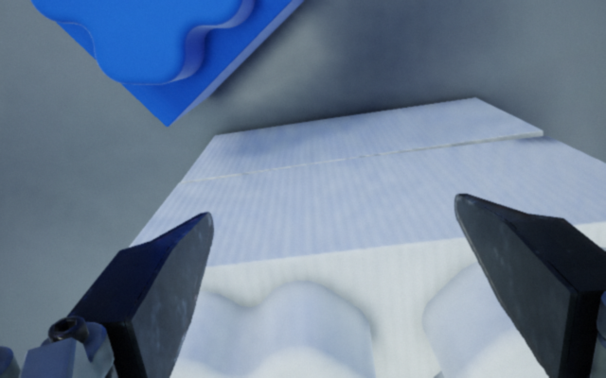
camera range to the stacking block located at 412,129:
0.41 m
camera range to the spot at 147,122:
0.51 m
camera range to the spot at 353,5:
0.46 m
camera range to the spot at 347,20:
0.46 m
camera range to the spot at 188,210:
0.31 m
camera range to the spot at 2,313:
0.60 m
